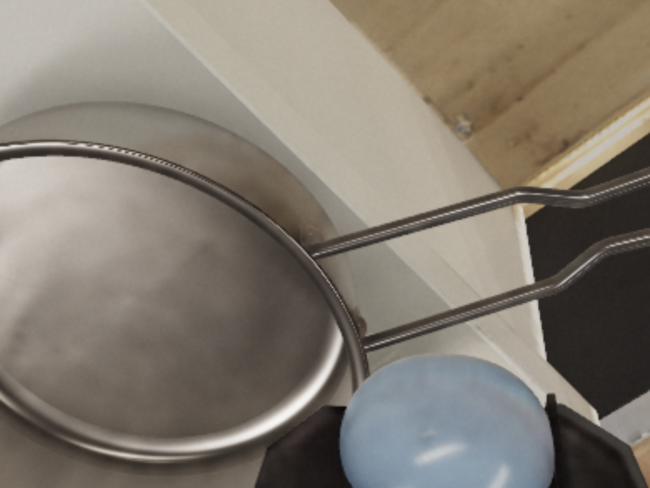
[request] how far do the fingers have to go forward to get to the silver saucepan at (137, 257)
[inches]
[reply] Roughly 2.6 inches
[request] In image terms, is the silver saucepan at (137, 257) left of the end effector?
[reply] Yes
